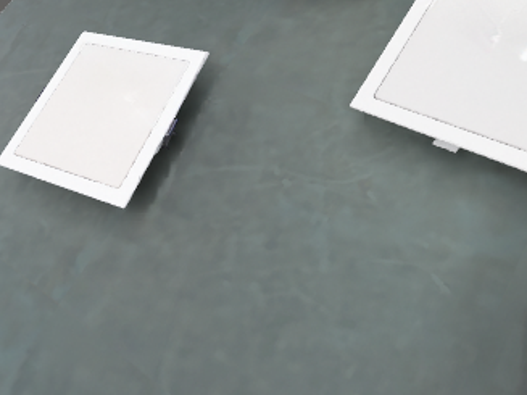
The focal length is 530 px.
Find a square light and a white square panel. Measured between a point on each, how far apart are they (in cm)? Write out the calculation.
Square light: at (97, 192), depth ≈ 40.3 cm
White square panel: at (134, 94), depth ≈ 44.1 cm
Difference across the image ≈ 8.2 cm
Depth difference = 44.1 - 40.3 = 3.8 cm
Straight-line distance = sqrt(difference across the image^2 + depth difference^2) = sqrt(8.2^2 + 3.8^2) = 9.0 cm
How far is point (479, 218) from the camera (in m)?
0.344
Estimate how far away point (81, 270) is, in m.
0.414
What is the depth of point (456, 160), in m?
0.367
